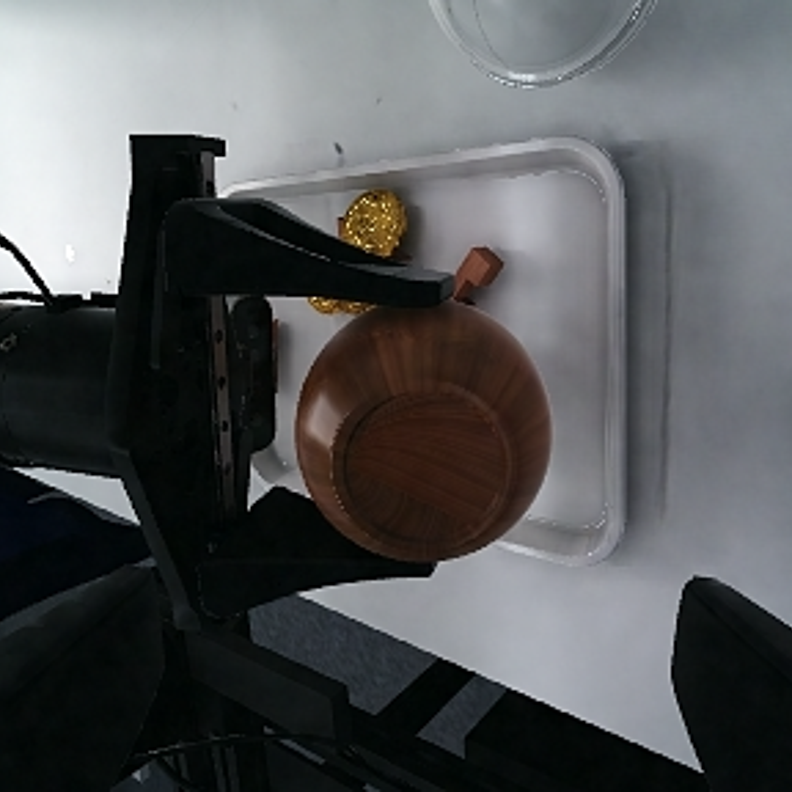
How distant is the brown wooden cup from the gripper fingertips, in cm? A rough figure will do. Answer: 7 cm
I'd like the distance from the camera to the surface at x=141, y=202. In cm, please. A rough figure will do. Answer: 20 cm
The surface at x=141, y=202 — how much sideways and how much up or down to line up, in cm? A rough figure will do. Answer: left by 8 cm and up by 7 cm
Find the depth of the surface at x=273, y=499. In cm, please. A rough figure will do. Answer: 25 cm
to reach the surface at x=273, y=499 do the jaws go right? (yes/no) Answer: no
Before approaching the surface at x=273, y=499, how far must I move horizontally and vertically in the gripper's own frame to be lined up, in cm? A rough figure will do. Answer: left by 5 cm and down by 4 cm
